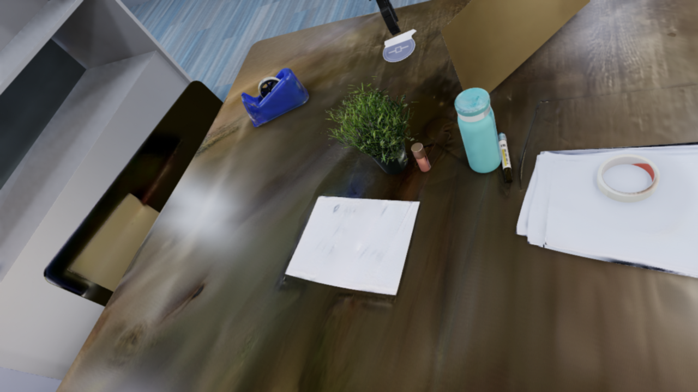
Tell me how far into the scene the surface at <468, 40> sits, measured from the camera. The depth is 0.85 m.
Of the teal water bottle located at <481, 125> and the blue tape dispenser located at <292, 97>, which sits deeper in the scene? The blue tape dispenser is farther.
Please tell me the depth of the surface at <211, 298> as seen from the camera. The surface at <211, 298> sits about 1.02 m away.
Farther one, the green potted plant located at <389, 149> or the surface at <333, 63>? Probably the surface at <333, 63>.
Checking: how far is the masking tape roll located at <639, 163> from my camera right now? I'd estimate 0.75 m.
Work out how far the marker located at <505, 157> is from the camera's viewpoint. 0.88 m.
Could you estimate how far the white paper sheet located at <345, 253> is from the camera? The depth is 0.92 m.
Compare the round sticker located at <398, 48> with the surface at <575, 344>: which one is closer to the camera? Should be the surface at <575, 344>.
